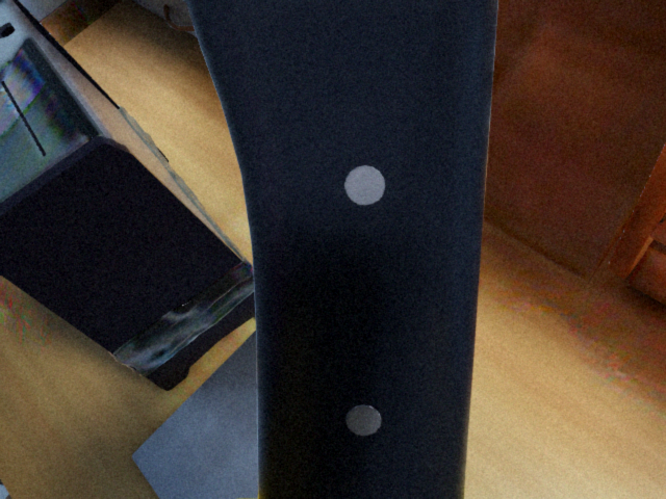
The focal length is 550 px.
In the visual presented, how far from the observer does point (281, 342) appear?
6.3cm

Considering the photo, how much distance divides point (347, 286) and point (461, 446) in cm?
2.6

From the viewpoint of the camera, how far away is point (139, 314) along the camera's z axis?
340mm

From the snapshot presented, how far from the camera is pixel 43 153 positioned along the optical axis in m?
0.257

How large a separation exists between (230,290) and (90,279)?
0.343 ft

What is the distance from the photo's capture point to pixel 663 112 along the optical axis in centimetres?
32.8

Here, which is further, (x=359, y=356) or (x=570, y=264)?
(x=570, y=264)

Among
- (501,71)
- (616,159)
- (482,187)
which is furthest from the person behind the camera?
(501,71)

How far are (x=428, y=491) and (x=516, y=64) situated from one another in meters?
0.366

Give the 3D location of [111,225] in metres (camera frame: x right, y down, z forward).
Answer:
(-0.113, -0.012, 0.280)

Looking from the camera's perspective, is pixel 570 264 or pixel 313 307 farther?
pixel 570 264

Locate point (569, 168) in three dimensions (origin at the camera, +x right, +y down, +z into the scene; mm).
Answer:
(161, -55, 373)

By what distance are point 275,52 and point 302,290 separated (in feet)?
0.082

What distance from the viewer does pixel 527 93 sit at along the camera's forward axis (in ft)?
1.240

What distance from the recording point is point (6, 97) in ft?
0.926

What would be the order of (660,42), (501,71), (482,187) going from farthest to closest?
(501,71), (660,42), (482,187)

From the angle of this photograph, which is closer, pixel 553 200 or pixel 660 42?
pixel 660 42

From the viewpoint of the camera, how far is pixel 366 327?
62mm

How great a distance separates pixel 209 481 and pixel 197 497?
0.013 m

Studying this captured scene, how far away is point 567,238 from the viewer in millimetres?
386

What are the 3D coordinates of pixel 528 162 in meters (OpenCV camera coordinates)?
(0.139, -0.062, 0.391)

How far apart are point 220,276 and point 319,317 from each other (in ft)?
1.023

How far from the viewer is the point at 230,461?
0.381 m
